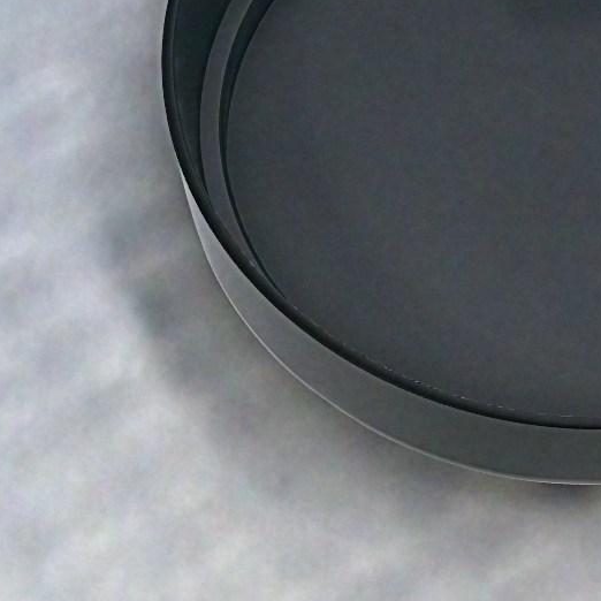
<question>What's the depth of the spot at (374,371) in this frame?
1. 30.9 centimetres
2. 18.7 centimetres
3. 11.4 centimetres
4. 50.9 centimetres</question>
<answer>1.</answer>
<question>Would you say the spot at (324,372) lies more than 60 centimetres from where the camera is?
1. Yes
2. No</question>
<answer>2.</answer>
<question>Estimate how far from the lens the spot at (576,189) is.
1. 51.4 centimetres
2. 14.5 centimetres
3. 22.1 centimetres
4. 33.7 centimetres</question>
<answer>4.</answer>
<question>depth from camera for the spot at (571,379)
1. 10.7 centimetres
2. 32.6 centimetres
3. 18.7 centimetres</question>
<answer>2.</answer>
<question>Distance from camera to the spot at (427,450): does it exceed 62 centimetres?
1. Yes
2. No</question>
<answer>2.</answer>
